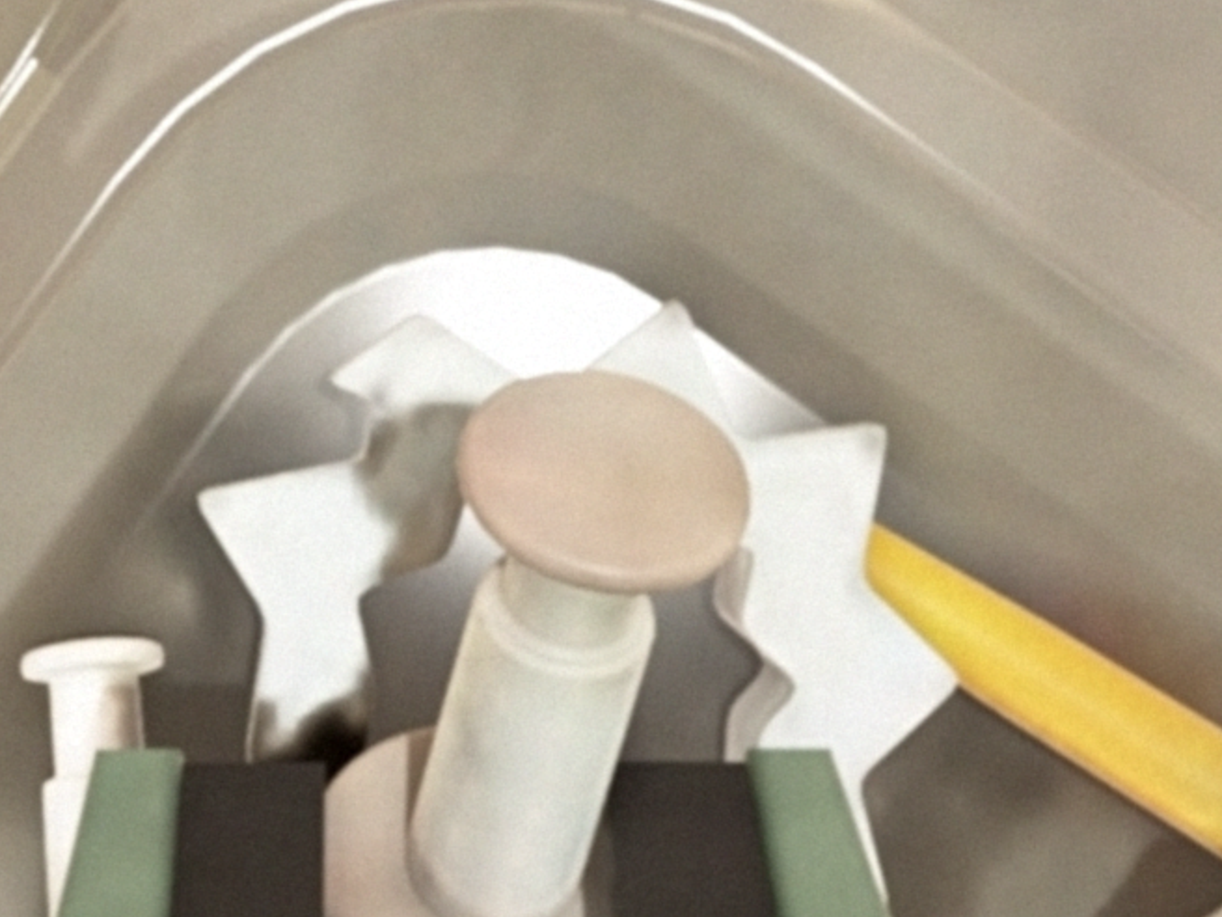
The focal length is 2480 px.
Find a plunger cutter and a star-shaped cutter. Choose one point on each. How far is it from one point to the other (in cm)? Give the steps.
Plunger cutter: pixel (563, 629), depth ≈ 11.5 cm
Star-shaped cutter: pixel (306, 533), depth ≈ 16.9 cm
Offset in the image plane ≈ 1.3 cm
Depth offset = 16.9 − 11.5 = 5.4 cm
Total distance = √(offset in the image plane² + depth offset²) = √(1.3² + 5.4²) = 5.6 cm
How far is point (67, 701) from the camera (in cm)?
17.5
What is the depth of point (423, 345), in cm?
16.9
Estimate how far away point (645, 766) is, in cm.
12.9
